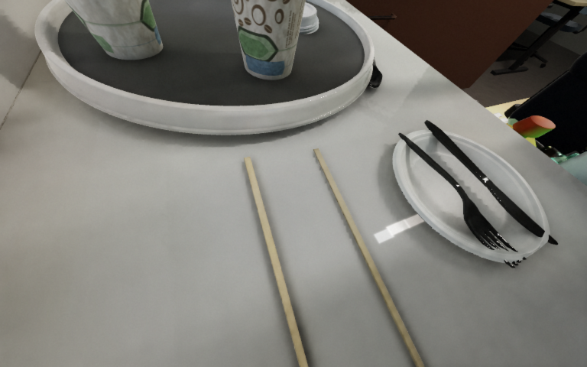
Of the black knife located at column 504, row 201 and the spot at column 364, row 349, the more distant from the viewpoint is the black knife located at column 504, row 201.
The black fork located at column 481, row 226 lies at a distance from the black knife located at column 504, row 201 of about 0.04 m.
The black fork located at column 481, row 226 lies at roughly 0.16 m from the camera.
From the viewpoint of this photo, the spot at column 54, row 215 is 0.14 m away.
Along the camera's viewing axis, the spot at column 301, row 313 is 0.12 m out.
